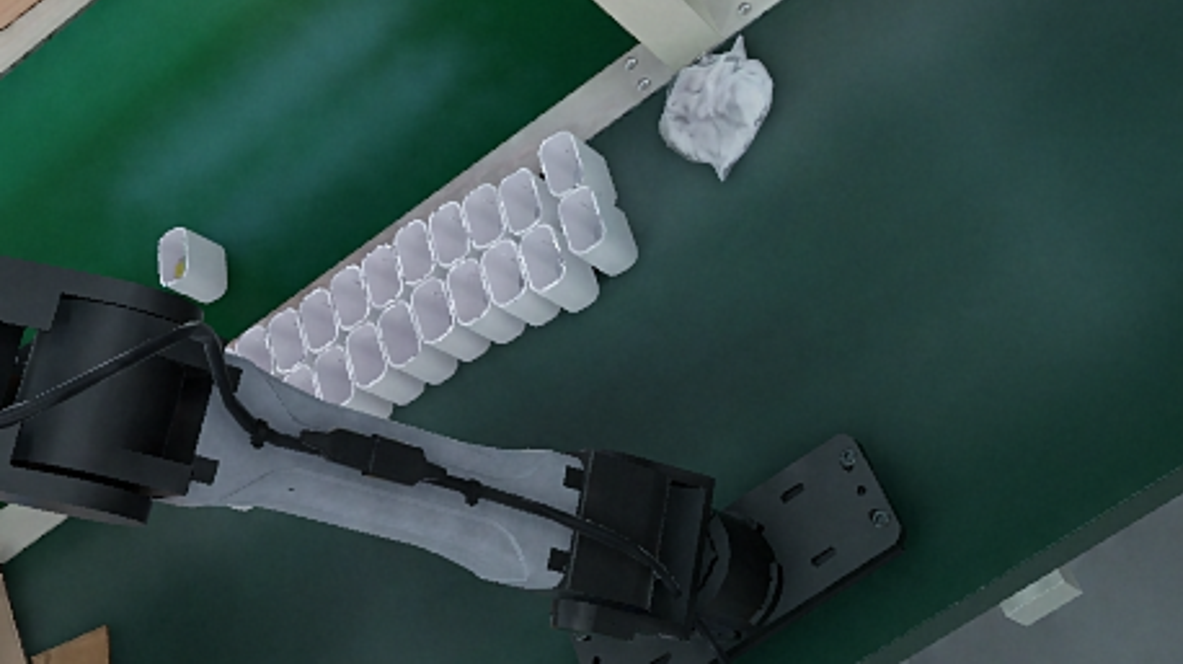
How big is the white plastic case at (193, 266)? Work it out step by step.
True span ≈ 5.6 cm
Edges: (157, 248), (226, 282)
Span in pixels = √((226 - 157)² + (282 - 248)²) = 77 px
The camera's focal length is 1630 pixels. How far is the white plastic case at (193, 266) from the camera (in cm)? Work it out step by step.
Depth = focal length · true span / span in pixels = 1630 · 5.6 / 77 = 118.5 cm
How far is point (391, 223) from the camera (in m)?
1.152
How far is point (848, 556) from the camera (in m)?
0.859
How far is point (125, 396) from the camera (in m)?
0.646
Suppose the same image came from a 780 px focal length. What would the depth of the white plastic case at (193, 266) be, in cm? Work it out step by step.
Depth = focal length · true span / span in pixels = 780 · 5.6 / 77 = 56.7 cm
